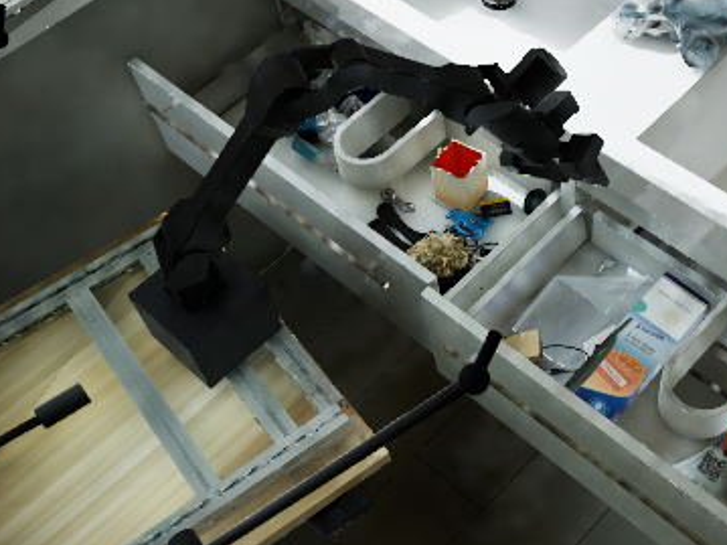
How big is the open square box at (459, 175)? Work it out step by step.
Real span ≈ 11.1 cm
Endpoints: (447, 204), (471, 147)
Span in the image = sqrt((471 - 447)^2 + (204 - 147)^2) = 62 px
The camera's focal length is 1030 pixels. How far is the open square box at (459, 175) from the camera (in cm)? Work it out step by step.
Distance from the camera = focal length * real span / span in the image = 1030 * 11.1 / 62 = 184.4 cm
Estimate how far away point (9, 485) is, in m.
1.452
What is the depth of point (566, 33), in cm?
185.5
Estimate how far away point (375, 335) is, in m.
2.438
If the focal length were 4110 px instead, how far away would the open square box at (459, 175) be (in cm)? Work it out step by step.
Distance from the camera = focal length * real span / span in the image = 4110 * 11.1 / 62 = 735.8 cm
